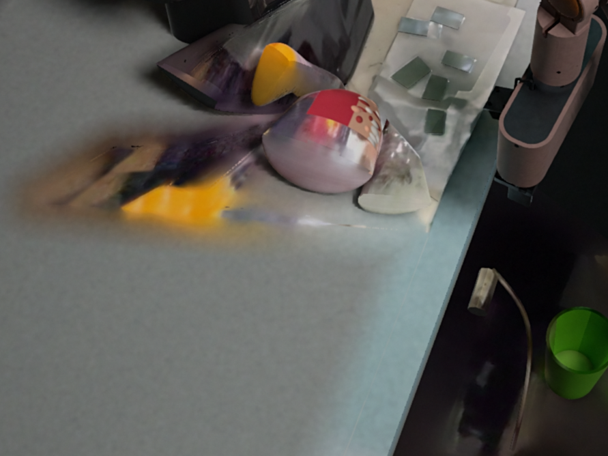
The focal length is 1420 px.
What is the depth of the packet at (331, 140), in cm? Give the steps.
Physical size ≈ 11.0 cm
Edges: (273, 123), (377, 155)
Apparent size = √((377 − 273)² + (155 − 123)²) = 109 px
Distance = focal length × physical size / apparent size = 1420 × 11.0 / 109 = 143.3 cm
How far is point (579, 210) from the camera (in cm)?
225.8
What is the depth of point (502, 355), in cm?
188.3
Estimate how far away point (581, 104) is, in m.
1.297
